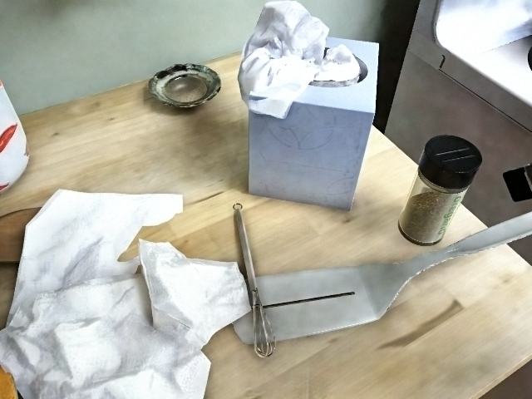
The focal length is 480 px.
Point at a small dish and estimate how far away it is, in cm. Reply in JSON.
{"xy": [194, 76], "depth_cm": 63.3}
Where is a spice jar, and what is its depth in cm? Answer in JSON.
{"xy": [431, 201], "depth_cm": 43.0}
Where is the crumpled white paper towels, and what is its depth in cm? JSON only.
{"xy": [50, 347], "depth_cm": 37.2}
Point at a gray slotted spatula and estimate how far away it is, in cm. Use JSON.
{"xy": [288, 322], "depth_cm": 41.6}
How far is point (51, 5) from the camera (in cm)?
53.6
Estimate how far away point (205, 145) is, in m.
0.569
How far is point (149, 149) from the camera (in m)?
0.562
